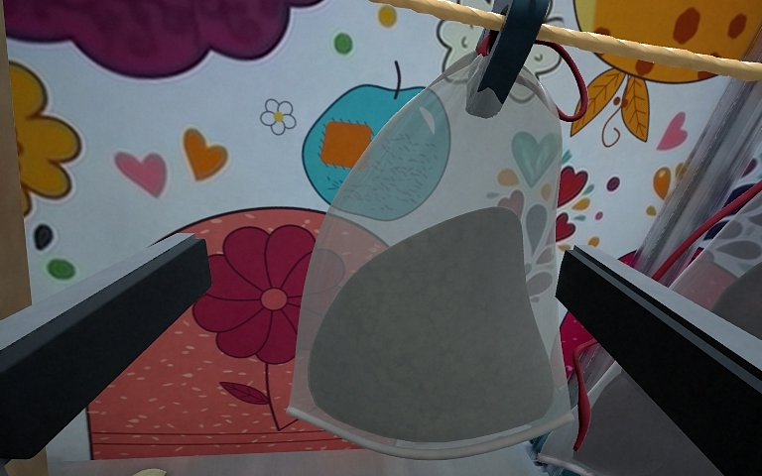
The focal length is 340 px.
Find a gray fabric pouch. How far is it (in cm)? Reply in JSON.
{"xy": [426, 263], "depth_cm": 10.6}
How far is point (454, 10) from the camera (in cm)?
8.8
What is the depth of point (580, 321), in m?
0.070
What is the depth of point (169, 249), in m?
0.069
